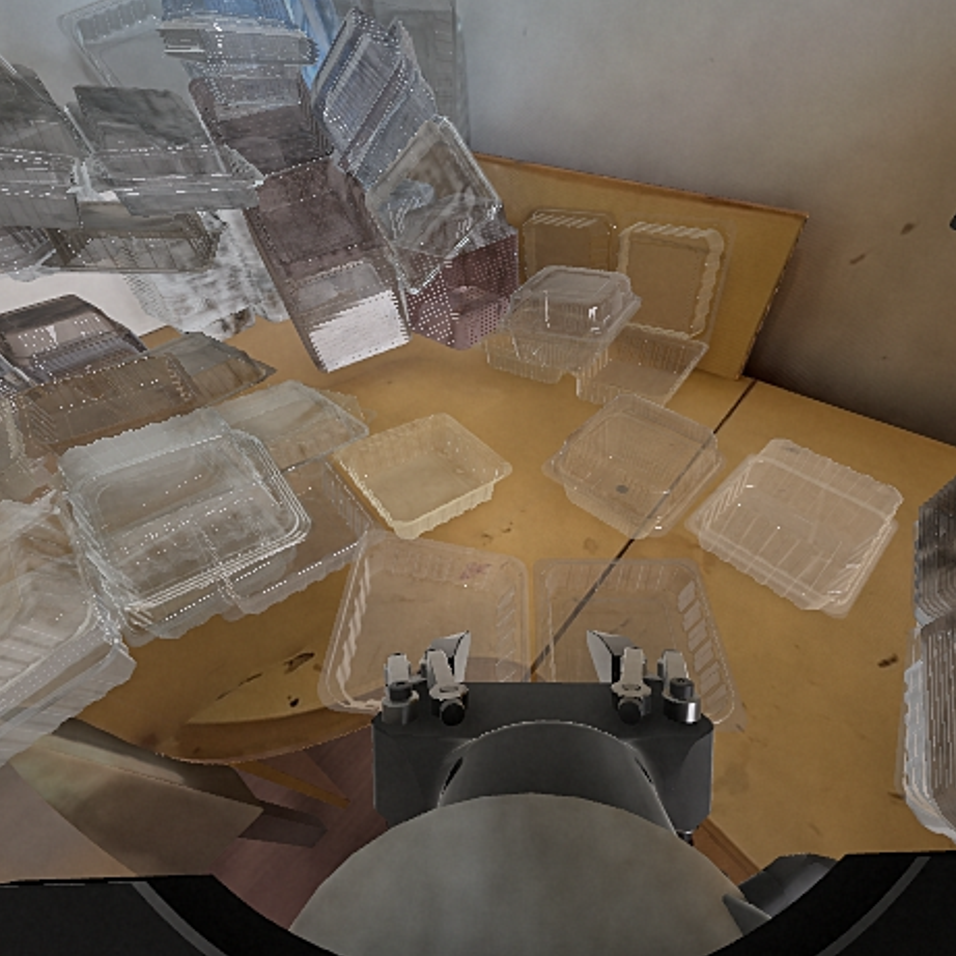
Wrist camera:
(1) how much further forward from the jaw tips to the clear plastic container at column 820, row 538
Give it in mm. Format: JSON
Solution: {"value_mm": 23}
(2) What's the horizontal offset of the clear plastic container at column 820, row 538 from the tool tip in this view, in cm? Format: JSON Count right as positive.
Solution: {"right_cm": 17.0}
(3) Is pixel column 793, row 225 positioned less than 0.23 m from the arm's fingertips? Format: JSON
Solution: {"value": false}
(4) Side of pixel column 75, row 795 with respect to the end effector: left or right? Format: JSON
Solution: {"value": "left"}
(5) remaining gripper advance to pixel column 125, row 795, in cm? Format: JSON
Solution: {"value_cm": 12.7}
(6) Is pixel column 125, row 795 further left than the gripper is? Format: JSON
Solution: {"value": true}
